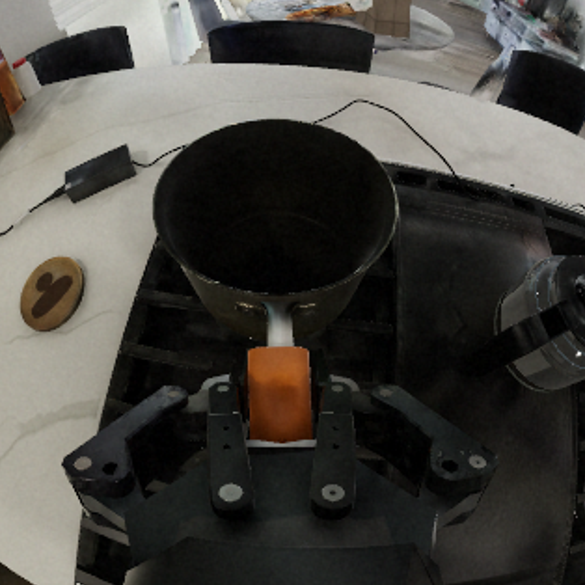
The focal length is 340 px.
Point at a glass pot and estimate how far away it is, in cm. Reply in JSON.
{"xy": [535, 330], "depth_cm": 19.9}
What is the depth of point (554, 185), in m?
0.449
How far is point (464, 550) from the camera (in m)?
0.204
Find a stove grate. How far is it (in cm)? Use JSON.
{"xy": [148, 293], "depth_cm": 32.4}
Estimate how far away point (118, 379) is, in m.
0.294
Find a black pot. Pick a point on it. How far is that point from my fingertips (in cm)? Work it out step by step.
Where the fingertips would meet: pixel (279, 364), depth ~ 17.6 cm
Black pot: pixel (282, 215), depth ~ 35.0 cm
Ahead = object depth - fingertip depth = 35.0 - 17.6 = 17.4 cm
Right of the fingertips ~ 0.3 cm
Down from the fingertips ~ -11.4 cm
Total distance = sqrt(ahead**2 + right**2 + down**2) = sqrt(17.4**2 + 0.3**2 + (-11.4)**2) = 20.8 cm
